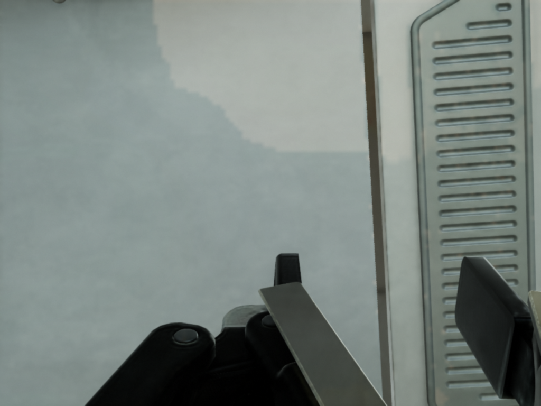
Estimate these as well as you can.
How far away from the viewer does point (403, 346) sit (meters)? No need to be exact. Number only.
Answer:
0.25
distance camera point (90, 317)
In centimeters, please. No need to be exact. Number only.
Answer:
25
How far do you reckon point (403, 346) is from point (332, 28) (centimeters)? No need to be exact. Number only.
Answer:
14
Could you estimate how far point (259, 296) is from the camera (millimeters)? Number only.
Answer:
246
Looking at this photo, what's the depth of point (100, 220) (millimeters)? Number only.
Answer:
247
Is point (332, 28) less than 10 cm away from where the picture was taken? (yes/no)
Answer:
No
